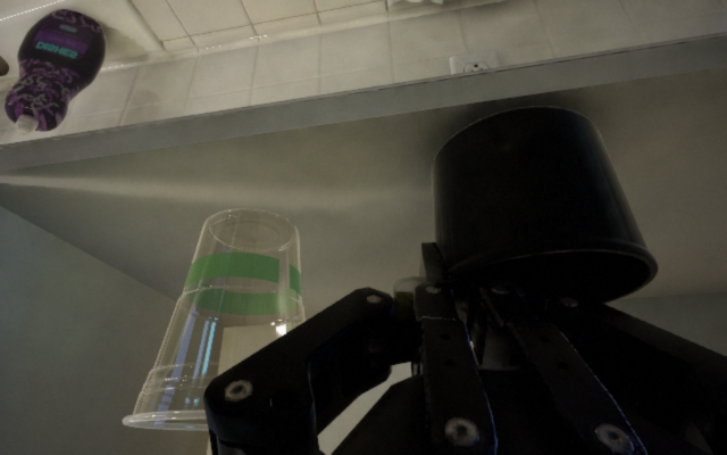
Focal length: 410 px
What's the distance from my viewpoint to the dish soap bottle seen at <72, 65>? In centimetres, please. 59.7 cm
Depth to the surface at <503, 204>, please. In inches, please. 5.3 in
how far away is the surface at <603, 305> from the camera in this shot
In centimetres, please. 11.6 cm
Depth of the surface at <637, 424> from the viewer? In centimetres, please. 8.1 cm
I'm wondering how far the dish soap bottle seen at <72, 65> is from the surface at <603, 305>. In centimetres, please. 73.9 cm
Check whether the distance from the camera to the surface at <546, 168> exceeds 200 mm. No
